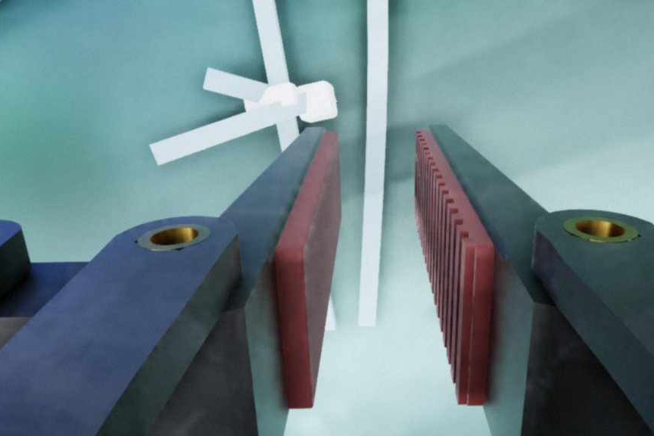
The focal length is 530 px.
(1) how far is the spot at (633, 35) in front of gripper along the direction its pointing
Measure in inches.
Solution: 0.7
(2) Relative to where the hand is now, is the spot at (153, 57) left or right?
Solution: left
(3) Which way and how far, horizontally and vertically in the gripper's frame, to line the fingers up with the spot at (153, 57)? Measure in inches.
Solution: left: 2.2 and up: 1.0
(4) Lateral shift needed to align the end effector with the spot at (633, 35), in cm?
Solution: right: 6.3
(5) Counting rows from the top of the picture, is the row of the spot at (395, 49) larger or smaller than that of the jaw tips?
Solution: smaller
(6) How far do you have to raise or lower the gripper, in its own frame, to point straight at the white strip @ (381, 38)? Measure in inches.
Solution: up: 1.2
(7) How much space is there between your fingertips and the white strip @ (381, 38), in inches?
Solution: 1.3
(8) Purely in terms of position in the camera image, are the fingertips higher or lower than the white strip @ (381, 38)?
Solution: lower
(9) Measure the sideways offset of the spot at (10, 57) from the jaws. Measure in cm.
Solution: left: 9.1
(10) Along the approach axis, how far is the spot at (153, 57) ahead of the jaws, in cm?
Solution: 1.9
